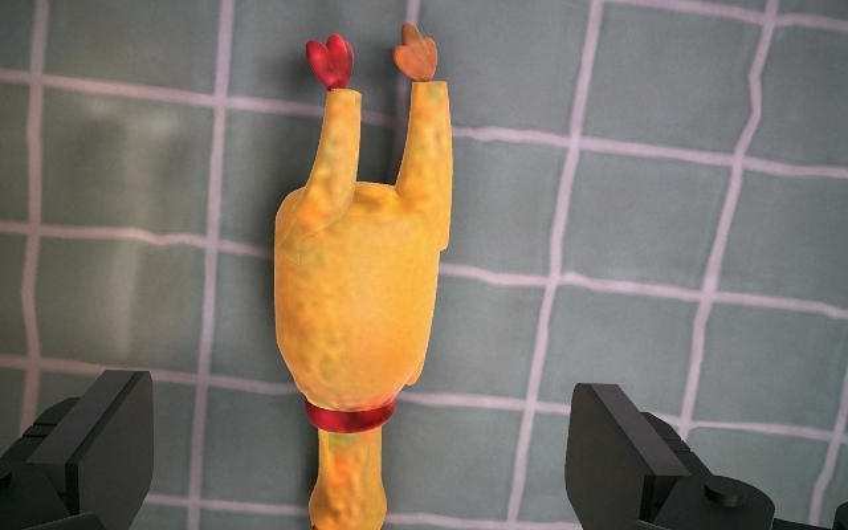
1. Q: Based on the wrist camera image, which vertical direction must the end effector shift to point directly at the spot at pixel (732, 215)? Answer in JSON.
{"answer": "up"}
2. Work out where to send the fingers, relative to themselves, to reach the spot at pixel (404, 261). I need it in mm. Answer in JSON. Use signs: + is right and up and forward.
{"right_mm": 10, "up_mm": 17, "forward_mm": 56}
3. Moving forward 30 mm along where it's aimed, does the hand stay short of the yellow rubber chicken at (353, 361)? Answer in JSON.
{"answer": true}
4. Looking down from my wrist, is the spot at pixel (294, 399) off to my left? Answer in JSON.
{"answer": true}
5. Do you need to move left to be aligned with the spot at pixel (732, 215)? Answer in JSON.
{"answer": false}
